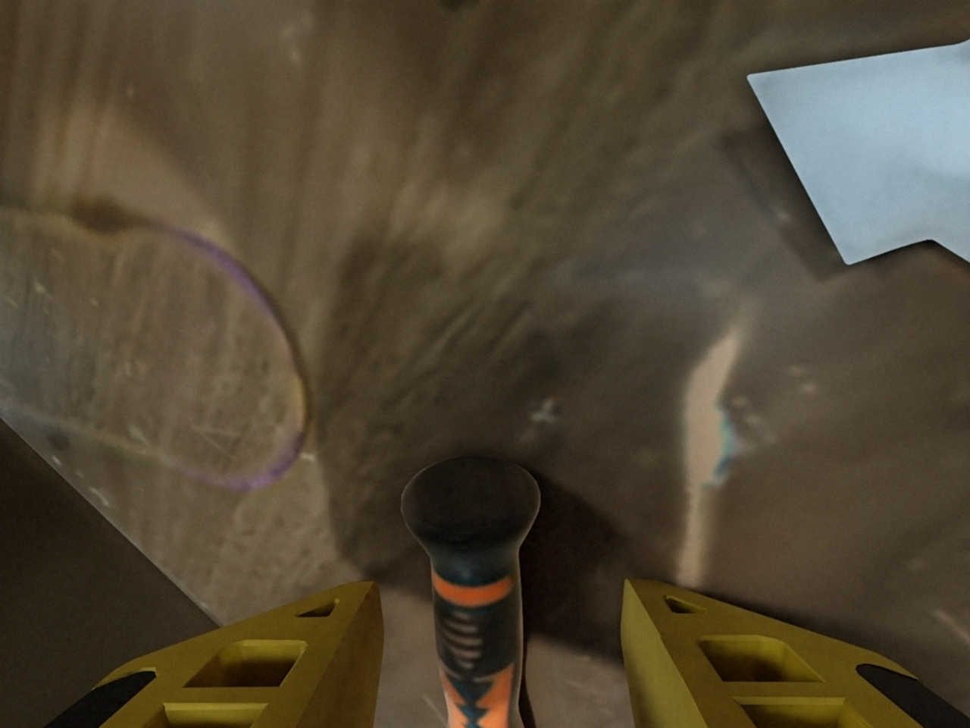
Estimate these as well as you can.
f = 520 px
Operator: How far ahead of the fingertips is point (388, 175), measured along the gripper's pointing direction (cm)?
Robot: 1.1 cm
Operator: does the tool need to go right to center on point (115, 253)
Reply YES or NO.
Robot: NO
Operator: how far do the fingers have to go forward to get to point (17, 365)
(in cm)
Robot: 4.7 cm
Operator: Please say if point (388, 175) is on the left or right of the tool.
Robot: left
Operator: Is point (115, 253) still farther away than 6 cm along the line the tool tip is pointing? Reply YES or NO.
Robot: NO
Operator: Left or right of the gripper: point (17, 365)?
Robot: left
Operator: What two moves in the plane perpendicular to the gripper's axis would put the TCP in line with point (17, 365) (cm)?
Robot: left: 11.8 cm / up: 2.4 cm
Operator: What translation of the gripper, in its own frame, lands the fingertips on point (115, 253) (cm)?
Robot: left: 7.5 cm / up: 5.3 cm / forward: 3.1 cm
